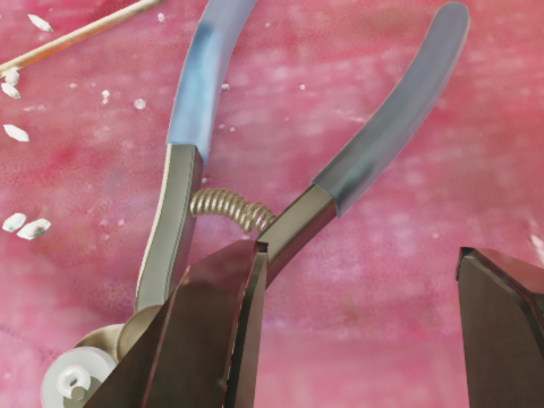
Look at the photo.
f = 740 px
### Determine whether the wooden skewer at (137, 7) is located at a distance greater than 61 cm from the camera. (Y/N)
N.

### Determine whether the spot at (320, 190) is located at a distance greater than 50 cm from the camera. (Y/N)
N.

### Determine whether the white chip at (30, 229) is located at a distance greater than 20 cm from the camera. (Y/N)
Y.

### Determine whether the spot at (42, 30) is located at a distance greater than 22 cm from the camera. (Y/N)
Y.

